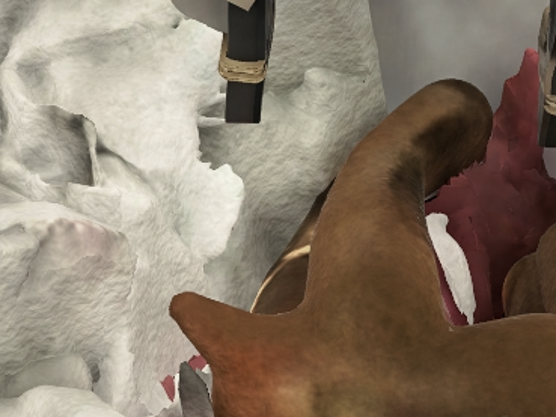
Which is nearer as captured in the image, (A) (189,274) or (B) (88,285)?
(B) (88,285)

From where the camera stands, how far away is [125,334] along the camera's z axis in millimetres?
513

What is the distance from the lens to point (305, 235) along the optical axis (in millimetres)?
560

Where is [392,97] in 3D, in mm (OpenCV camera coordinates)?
(31, -30, 609)

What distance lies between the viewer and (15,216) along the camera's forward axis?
1.624 ft

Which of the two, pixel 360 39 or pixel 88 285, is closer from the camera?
pixel 88 285

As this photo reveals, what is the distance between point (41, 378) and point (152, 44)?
0.304 feet

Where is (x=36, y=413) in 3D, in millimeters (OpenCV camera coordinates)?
(-50, 43, 480)

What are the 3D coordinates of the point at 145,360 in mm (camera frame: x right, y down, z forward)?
(-30, 35, 526)

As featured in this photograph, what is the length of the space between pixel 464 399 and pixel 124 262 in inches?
3.20

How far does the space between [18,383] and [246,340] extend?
0.050 meters

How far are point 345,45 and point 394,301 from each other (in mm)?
99

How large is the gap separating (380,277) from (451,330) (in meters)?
0.019

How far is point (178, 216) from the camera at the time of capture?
0.539 meters

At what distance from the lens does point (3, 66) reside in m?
0.544

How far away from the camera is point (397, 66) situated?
1.974ft

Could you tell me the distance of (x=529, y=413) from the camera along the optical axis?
477 mm

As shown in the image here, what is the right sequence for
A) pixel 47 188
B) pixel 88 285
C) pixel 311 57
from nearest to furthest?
pixel 88 285, pixel 47 188, pixel 311 57

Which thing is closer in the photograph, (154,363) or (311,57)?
(154,363)

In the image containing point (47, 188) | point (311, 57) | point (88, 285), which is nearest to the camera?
point (88, 285)

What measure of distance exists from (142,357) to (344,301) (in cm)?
5.5

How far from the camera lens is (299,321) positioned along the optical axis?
0.502m

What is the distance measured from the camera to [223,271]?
561mm
